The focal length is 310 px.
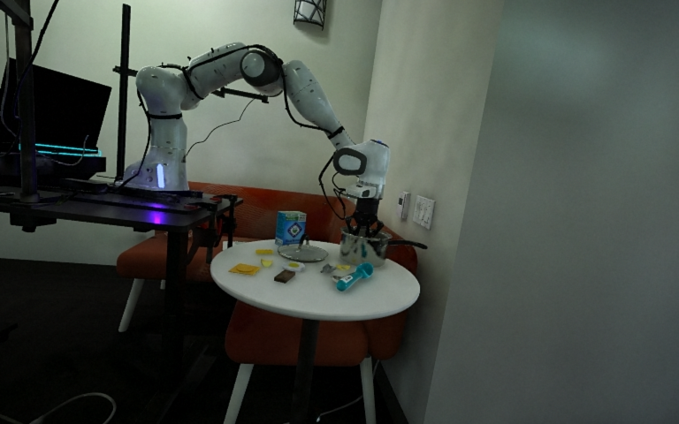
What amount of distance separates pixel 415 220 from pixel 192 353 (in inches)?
46.42

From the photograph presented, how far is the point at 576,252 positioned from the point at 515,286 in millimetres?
256

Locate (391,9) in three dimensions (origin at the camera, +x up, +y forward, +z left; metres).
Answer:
(1.310, 2.027, -0.334)

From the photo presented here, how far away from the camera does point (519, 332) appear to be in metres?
1.10

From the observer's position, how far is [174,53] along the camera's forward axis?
6.959 ft

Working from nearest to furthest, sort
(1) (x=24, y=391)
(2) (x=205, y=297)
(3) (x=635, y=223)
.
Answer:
1. (3) (x=635, y=223)
2. (1) (x=24, y=391)
3. (2) (x=205, y=297)

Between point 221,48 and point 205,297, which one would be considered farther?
point 205,297

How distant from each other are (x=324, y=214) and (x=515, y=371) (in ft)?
4.84

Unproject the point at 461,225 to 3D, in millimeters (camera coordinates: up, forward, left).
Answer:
(-43, 986, -382)

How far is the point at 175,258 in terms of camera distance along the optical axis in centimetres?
111.9

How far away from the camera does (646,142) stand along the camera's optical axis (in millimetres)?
1072

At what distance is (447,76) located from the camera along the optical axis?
1170 mm

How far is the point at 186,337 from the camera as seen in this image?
170.8 cm

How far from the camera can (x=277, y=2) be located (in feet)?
7.12

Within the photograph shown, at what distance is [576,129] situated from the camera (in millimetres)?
1008

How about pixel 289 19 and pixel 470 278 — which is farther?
pixel 289 19

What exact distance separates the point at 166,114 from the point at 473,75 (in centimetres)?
99.2

